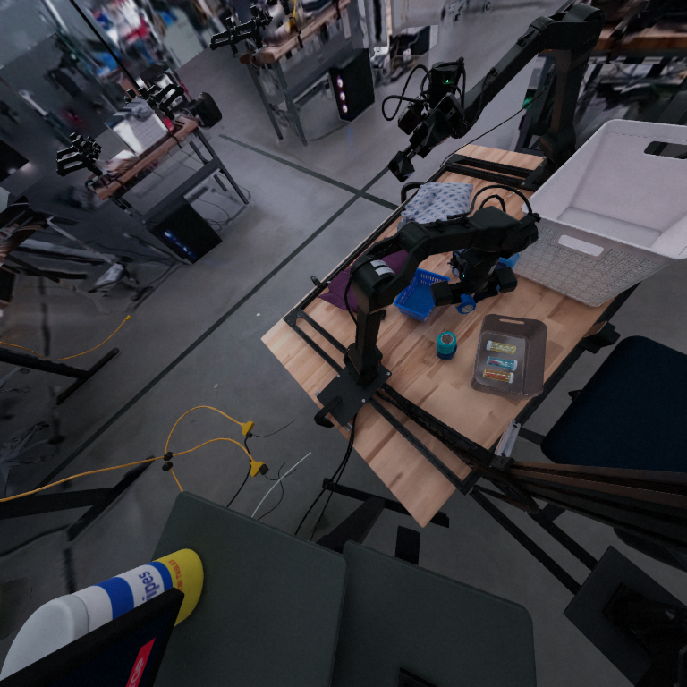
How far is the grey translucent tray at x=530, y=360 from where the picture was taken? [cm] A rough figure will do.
59 cm.
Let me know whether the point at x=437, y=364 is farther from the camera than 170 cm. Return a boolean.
False
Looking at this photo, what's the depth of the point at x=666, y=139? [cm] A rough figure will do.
55 cm.
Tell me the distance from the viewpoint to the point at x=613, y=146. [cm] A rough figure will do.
61 cm.
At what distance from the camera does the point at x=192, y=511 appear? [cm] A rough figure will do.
55 cm.
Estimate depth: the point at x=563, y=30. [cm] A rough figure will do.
48 cm.
